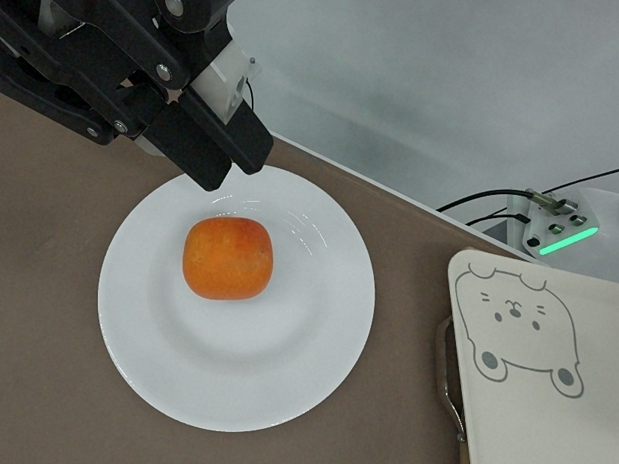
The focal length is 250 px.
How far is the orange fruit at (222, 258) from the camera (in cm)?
17.6
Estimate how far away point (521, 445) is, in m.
0.19
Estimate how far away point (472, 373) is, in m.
0.21
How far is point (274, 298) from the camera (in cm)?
22.8
